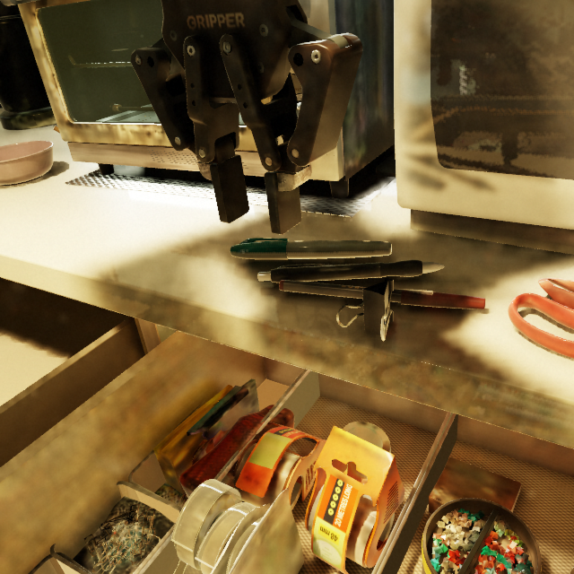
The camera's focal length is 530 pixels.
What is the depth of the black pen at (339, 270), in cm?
41.0
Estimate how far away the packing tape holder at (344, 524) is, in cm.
41.7
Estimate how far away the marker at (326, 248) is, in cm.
45.1
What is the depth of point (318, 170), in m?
0.532
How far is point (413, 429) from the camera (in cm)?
53.8
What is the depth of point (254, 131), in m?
0.268
